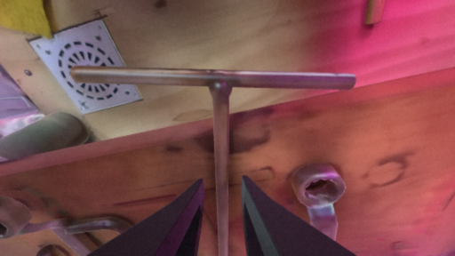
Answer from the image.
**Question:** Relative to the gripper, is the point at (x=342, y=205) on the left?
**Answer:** Nope

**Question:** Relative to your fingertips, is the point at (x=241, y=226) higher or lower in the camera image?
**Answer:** In the camera image, the point at (x=241, y=226) appears lower than the fingertips.

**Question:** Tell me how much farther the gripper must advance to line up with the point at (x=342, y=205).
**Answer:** Measured along the approach axis, the fingertips are short of the point at (x=342, y=205) by 0.016 meters.

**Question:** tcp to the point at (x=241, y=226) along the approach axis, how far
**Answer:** For the fingertips to be even with the point at (x=241, y=226), the arm must advance 0.020 meters.

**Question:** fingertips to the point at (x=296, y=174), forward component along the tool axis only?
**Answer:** The approach depth from the fingertips to the point at (x=296, y=174) is about 0.007 meters.

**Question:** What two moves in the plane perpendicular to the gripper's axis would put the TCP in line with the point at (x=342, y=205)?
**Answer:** To center the point at (x=342, y=205) on the tool axis, the gripper moves 0.088 meters right and 0.031 meters down.

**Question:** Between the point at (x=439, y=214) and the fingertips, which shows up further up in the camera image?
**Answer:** In the camera image, the fingertips appear further up.

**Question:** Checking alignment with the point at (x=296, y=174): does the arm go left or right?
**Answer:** Relative to the end effector, the point at (x=296, y=174) falls on the right.

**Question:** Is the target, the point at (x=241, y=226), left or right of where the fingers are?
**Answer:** The point at (x=241, y=226) is positioned to the gripper's right.

